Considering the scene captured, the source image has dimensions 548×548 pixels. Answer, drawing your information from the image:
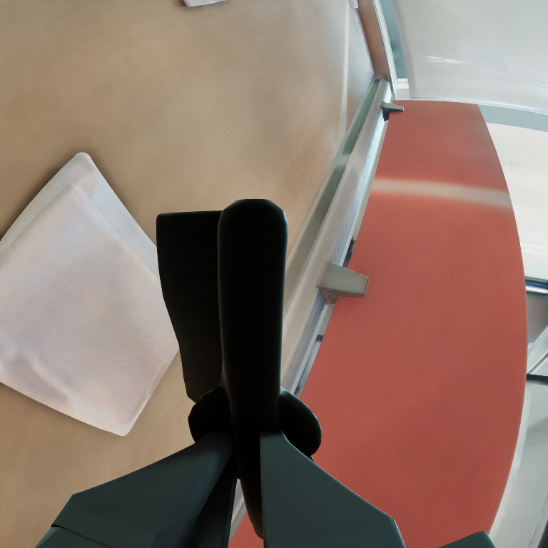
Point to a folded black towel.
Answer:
(243, 259)

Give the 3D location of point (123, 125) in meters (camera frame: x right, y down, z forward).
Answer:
(-0.117, -0.115, 0.176)

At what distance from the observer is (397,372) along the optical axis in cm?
32.6

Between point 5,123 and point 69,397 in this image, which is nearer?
point 5,123

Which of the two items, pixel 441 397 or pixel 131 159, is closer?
pixel 131 159

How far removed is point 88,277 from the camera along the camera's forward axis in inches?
6.49

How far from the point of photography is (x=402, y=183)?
52.5 cm

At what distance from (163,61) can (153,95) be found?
0.126 ft

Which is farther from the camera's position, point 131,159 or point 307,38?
point 307,38

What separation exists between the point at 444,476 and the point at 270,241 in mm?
356

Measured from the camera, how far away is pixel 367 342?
366 mm

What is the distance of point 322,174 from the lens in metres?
0.511

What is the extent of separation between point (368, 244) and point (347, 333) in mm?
168

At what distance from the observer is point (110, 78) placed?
0.153 metres

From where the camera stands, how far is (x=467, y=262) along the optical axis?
37.3cm

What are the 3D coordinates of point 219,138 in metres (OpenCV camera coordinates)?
(-0.058, -0.143, 0.269)

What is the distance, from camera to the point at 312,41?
0.411 m

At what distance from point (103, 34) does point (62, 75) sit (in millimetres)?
52
